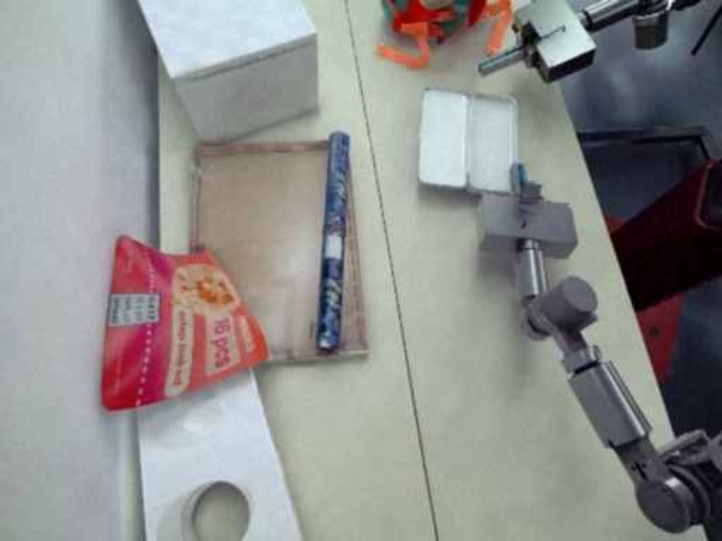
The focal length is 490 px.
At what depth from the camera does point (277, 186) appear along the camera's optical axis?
0.868 meters

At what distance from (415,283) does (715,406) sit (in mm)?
1331

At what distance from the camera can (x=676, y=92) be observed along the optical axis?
1985 mm

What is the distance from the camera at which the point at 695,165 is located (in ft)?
6.137

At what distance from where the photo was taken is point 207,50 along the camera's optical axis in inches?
29.46

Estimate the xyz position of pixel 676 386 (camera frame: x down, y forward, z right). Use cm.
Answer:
(37.4, 158.1, 101.4)

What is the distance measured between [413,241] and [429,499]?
41.6 centimetres

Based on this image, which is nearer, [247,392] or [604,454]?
[247,392]

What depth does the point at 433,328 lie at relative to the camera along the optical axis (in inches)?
32.06

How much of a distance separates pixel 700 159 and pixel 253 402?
1965mm

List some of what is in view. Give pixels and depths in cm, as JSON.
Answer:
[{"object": "blue patterned roll", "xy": [325, 340], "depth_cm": 74.0}, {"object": "red food pouch", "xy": [169, 323], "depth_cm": 68.3}]

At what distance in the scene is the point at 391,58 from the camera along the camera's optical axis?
99.6cm

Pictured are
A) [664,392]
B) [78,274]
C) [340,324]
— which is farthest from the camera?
[664,392]

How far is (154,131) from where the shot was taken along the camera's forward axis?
96.9cm

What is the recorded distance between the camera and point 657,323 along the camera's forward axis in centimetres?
131.4

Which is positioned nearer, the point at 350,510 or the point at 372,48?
the point at 350,510

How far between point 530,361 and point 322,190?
17.99 inches

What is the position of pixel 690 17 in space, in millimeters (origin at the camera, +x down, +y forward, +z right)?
(-1096, 2126, 1425)
